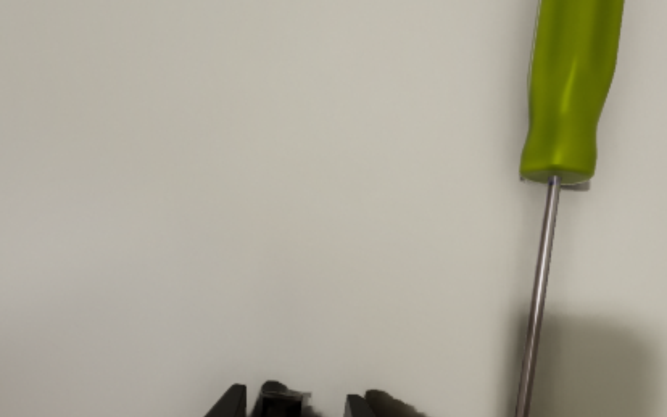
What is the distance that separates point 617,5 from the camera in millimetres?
126

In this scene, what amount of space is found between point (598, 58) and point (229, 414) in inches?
4.45

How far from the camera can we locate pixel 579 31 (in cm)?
12.3

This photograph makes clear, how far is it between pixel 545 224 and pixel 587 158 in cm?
1.7

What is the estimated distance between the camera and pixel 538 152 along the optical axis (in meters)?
0.122

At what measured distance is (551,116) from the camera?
0.123m

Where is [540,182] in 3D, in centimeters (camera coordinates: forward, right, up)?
(13.2, 5.2, 0.6)

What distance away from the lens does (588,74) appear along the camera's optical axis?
0.121 metres

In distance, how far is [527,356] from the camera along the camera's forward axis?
0.117m

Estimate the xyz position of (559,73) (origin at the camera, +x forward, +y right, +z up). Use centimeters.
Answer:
(12.3, 5.1, 3.0)

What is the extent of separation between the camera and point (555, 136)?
12.1cm

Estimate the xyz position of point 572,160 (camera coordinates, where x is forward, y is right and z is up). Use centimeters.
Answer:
(11.8, 5.3, 1.0)

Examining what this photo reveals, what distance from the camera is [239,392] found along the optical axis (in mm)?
96

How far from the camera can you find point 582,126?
12.1 centimetres
